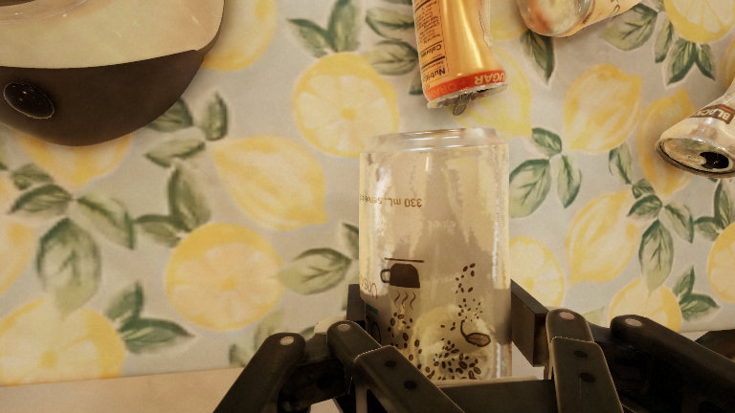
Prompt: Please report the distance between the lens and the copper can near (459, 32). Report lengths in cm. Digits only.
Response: 19.6

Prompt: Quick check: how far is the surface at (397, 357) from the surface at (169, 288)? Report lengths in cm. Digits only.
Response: 19.8

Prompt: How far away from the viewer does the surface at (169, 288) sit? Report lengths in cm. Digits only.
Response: 22.7

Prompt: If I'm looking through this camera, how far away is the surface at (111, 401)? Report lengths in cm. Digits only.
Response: 92.0

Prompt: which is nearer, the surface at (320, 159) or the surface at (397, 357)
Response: surface at (397, 357)

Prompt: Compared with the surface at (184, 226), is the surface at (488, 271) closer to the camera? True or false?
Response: True.

